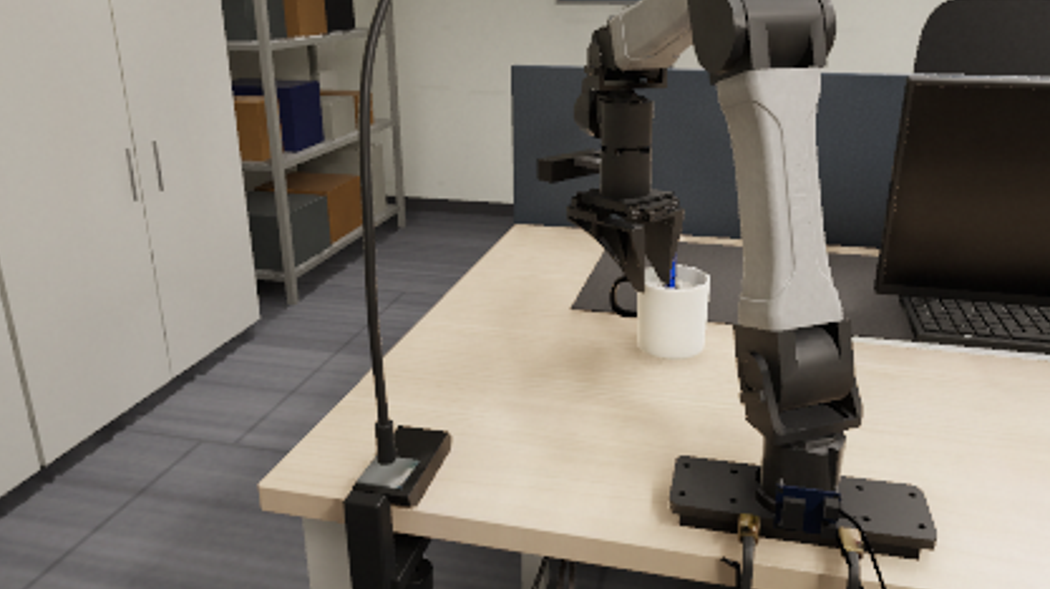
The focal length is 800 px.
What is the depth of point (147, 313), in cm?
220.5
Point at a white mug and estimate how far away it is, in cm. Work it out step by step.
Location: (673, 310)
Opposite edges: (612, 312), (707, 312)
Span in pixels = 707 - 612 = 95 px
Real span ≈ 11.6 cm
Depth = focal length · real span / span in pixels = 800 · 11.6 / 95 = 97.7 cm
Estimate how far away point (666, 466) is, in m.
0.714
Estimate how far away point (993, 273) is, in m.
1.011
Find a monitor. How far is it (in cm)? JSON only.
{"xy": [1043, 159], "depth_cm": 94.1}
